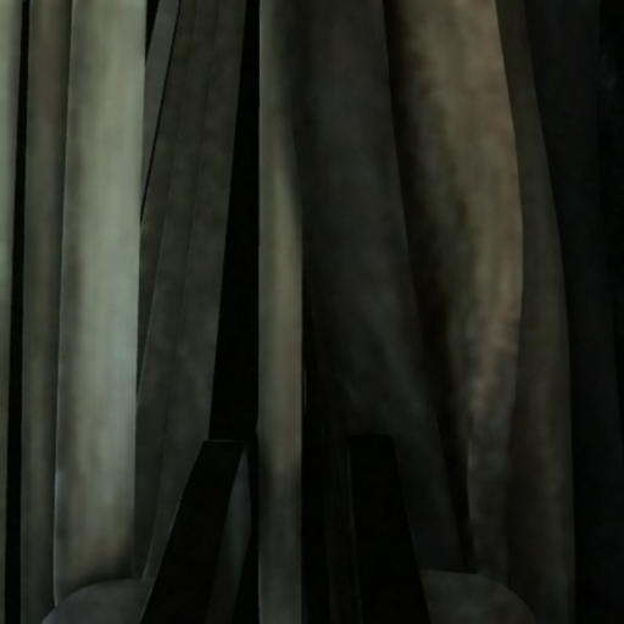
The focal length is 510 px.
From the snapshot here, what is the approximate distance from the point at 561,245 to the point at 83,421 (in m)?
0.070

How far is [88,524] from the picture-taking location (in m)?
0.064

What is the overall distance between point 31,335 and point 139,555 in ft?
0.199

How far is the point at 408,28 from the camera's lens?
7.1 cm

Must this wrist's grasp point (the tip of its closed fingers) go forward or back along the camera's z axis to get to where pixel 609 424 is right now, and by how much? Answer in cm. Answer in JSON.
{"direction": "back", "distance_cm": 2.3}

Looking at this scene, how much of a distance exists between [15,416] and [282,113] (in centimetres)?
7.7

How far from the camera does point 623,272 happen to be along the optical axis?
63mm

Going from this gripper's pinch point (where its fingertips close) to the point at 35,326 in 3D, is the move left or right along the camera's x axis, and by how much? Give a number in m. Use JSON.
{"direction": "left", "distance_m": 0.036}

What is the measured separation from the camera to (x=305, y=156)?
0.080 m

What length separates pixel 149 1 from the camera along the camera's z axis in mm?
210

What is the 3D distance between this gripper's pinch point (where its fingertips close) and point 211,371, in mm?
46

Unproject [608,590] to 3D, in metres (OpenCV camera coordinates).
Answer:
(0.040, 0.038, 0.069)

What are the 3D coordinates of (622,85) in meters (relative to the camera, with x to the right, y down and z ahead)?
(0.038, -0.028, 0.063)

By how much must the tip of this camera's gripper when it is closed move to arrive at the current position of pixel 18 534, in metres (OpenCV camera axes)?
(-0.054, 0.014, 0.008)

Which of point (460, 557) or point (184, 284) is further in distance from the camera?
point (184, 284)

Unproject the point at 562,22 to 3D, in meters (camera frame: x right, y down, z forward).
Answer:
(0.035, -0.040, 0.070)

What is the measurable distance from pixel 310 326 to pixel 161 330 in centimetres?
10.4

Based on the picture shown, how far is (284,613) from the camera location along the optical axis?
0.085 m

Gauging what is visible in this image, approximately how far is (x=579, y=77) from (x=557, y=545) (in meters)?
0.066

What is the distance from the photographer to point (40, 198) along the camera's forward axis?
0.073 m

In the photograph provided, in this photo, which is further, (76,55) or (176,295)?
(176,295)

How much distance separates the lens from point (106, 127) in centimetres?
6.7

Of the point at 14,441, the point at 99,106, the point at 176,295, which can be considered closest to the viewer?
the point at 99,106

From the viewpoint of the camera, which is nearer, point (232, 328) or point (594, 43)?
point (594, 43)

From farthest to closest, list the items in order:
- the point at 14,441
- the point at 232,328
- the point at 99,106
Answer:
the point at 232,328
the point at 14,441
the point at 99,106

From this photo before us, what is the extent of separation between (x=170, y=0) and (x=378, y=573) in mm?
216

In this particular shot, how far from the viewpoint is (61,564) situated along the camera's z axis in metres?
0.064
